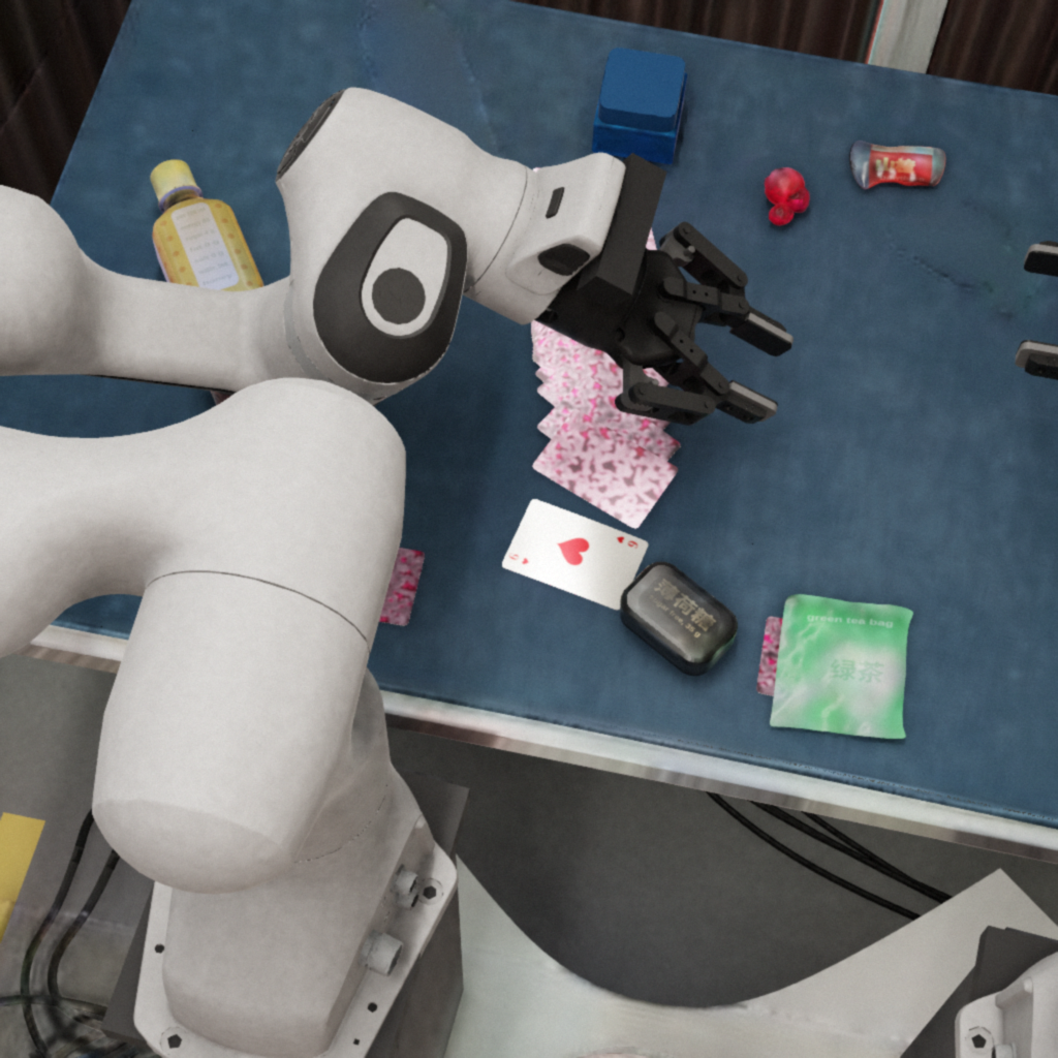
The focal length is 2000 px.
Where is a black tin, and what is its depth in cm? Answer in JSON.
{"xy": [666, 592], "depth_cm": 131.8}
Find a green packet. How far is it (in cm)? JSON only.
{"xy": [863, 649], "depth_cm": 132.2}
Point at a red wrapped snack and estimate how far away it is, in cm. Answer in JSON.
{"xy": [875, 162], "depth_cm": 150.0}
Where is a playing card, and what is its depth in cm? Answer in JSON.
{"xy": [565, 558], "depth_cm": 135.5}
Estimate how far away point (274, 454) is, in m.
0.930
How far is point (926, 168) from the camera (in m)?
1.499
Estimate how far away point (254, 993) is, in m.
1.133
